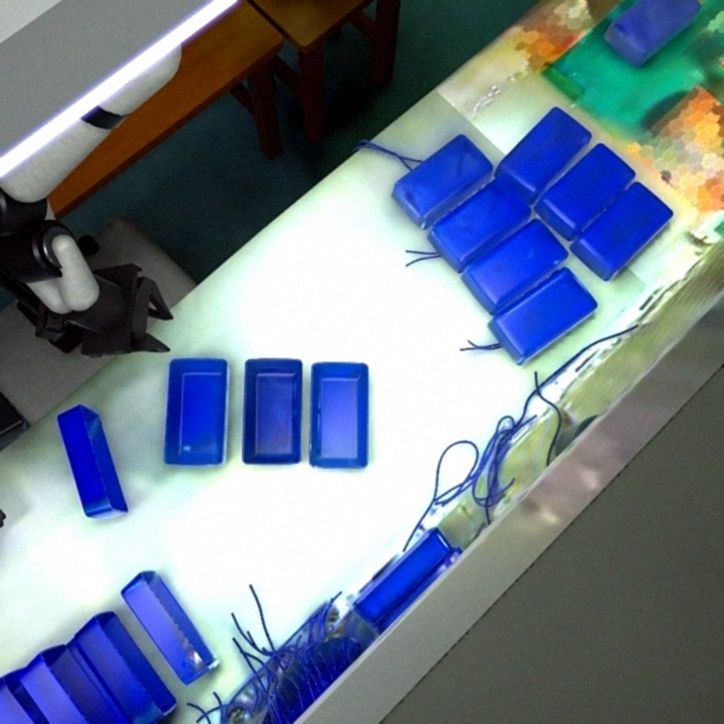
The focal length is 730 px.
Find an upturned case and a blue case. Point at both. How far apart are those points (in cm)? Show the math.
Upturned case: pixel (538, 245), depth ≈ 102.9 cm
Blue case: pixel (199, 406), depth ≈ 99.2 cm
Offset across the image ≈ 52.3 cm
Depth offset = 102.9 - 99.2 = 3.7 cm
Straight-line distance = sqrt(offset across the image^2 + depth offset^2) = sqrt(52.3^2 + 3.7^2) = 52.4 cm
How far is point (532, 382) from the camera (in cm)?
101.5
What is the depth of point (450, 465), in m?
0.98
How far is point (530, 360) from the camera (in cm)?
102.3
